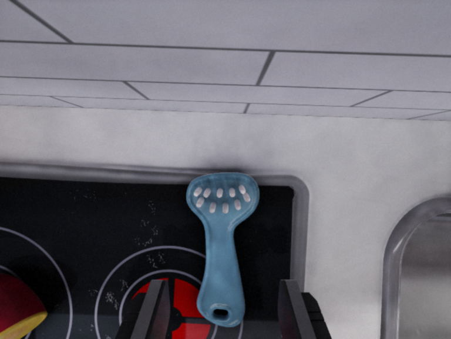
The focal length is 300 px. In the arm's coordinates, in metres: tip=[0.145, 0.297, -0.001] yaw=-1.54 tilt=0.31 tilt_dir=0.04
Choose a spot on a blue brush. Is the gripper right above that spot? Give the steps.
Blue brush: at (219, 201)
Where the gripper would land: (224, 264)
Gap right in the image ~ -0.003 m
Gap up in the image ~ 0.037 m
Image right, in the arm's axes = (cos(yaw), sin(yaw)) = (cos(-1.54), sin(-1.54)) = (0.031, -1.000)
Image up, in the arm's axes = (-sin(yaw), cos(yaw)) = (1.000, 0.031)
Move = gap right * image right + gap up * image up = -0.003 * (0.031, -1.000) + 0.037 * (1.000, 0.031) = (0.037, 0.004) m
Target = tip + move = (0.145, 0.297) + (0.037, 0.004) = (0.182, 0.301) m
Length of the move = sqrt(0.037**2 + 0.004**2) = 0.037 m
Lined up (within 0.02 m)? 0.037 >= 0.02, so no
